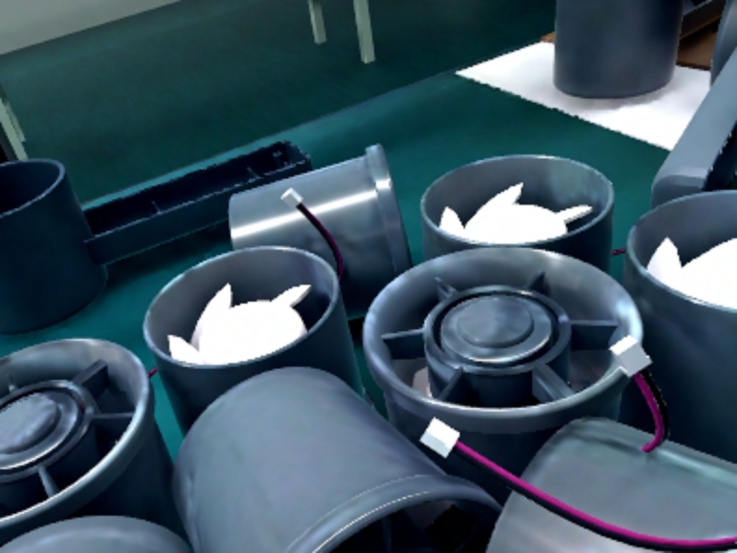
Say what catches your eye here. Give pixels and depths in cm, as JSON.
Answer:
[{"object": "gray housing", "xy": [32, 222], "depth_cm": 25.7}]

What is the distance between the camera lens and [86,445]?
0.487ft

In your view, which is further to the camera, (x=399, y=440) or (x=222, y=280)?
(x=222, y=280)

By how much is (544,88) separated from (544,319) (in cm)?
28.5

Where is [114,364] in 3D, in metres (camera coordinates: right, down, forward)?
(-0.065, 0.022, 0.169)

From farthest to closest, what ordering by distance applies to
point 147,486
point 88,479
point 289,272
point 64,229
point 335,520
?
point 64,229, point 289,272, point 147,486, point 88,479, point 335,520

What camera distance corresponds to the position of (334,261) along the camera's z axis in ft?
0.723

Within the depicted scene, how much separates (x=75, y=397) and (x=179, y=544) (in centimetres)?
4.9

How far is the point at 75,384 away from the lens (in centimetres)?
16.2

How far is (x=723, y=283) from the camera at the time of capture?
6.81 inches

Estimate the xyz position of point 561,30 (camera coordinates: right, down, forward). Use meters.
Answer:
(0.099, -0.128, 0.377)

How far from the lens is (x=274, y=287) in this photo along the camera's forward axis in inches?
8.14

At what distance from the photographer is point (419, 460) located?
0.135 meters

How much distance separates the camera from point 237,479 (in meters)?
0.133

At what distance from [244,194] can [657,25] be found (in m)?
0.238

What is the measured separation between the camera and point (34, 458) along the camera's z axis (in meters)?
0.143

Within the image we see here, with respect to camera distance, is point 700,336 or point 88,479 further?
point 700,336

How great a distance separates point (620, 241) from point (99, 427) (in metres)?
0.207
